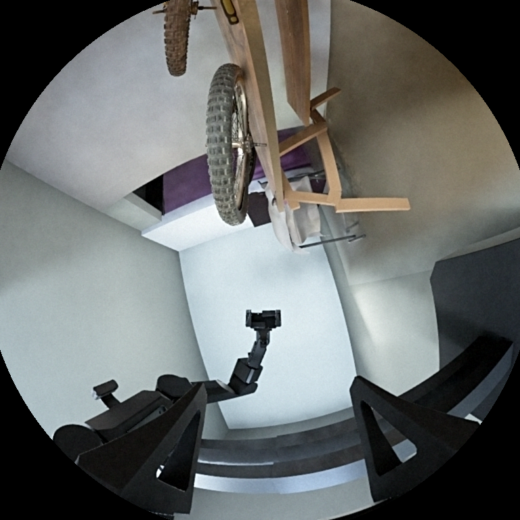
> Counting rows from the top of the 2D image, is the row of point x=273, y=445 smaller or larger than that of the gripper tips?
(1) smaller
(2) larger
(2)
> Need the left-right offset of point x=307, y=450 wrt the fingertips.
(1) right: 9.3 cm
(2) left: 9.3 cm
(1)
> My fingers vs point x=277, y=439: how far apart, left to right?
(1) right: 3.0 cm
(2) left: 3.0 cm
(1)
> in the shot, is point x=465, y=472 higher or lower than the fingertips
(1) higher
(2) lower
(2)
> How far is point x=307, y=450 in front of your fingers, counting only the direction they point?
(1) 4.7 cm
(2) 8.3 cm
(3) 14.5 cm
(2)
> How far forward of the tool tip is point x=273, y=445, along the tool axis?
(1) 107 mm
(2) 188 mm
(1)
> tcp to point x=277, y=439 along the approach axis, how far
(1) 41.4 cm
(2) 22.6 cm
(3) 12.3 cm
(3)
